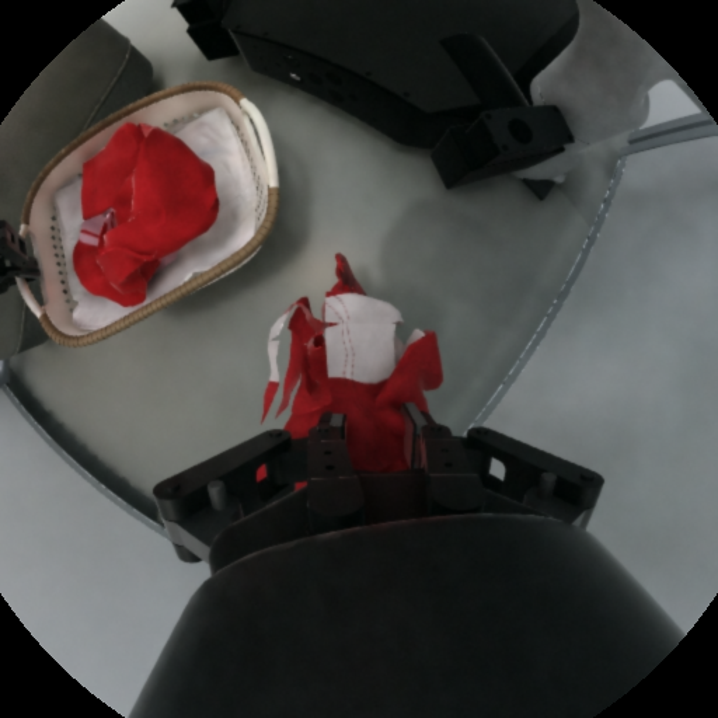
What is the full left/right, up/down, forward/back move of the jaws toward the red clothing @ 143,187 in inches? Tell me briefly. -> 6.7 inches to the left, 6.4 inches up and 1.0 inches forward, relative to the hand.
